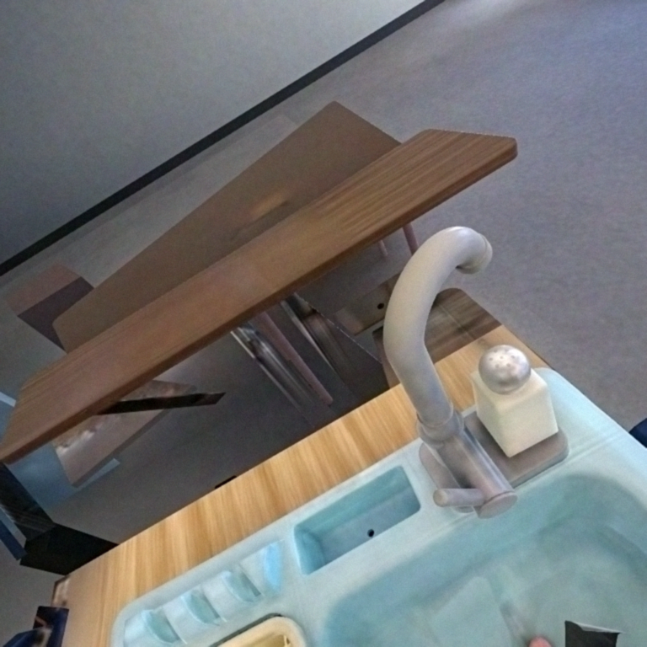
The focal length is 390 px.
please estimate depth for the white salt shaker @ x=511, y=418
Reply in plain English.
Looks like 22.1 centimetres.
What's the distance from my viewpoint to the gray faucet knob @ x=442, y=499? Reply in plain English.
I'd say 18.9 centimetres.
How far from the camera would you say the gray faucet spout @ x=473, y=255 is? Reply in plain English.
The depth is 19.5 centimetres.
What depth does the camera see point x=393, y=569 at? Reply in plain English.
I'd say 25.0 centimetres.
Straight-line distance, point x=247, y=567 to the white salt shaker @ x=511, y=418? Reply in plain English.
Best guess: 20.0 centimetres.
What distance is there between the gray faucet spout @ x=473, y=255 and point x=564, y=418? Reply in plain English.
14.8 centimetres or so.
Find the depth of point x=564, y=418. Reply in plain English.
I'd estimate 26.2 centimetres.
